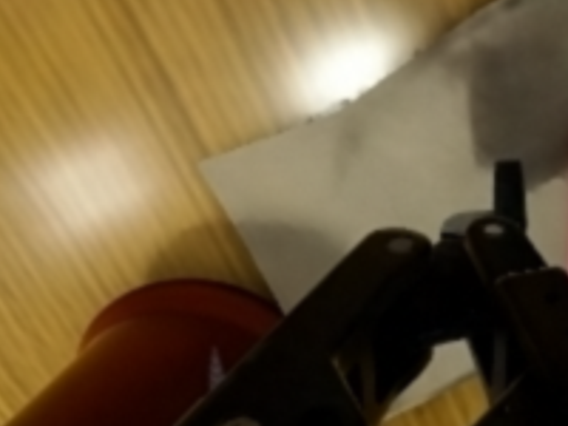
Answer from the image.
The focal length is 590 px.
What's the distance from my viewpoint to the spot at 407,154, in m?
0.179 meters.

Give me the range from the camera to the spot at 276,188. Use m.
0.201 meters.

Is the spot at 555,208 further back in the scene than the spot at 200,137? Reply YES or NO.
NO.

